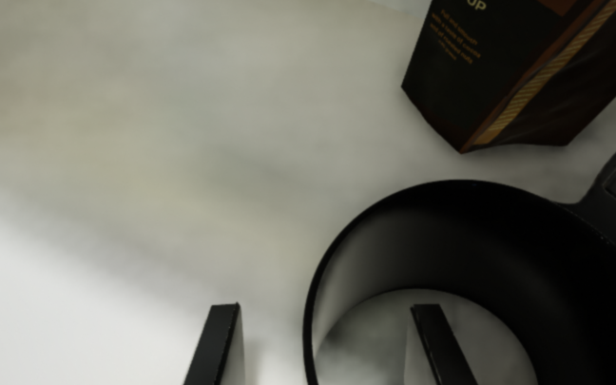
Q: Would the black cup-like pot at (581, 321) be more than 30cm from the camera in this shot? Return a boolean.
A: false
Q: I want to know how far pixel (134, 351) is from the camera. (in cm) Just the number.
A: 15.4
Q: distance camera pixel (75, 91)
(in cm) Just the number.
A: 21.6
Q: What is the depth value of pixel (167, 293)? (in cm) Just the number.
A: 16.6
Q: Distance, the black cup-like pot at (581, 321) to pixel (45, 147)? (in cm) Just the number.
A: 19.6
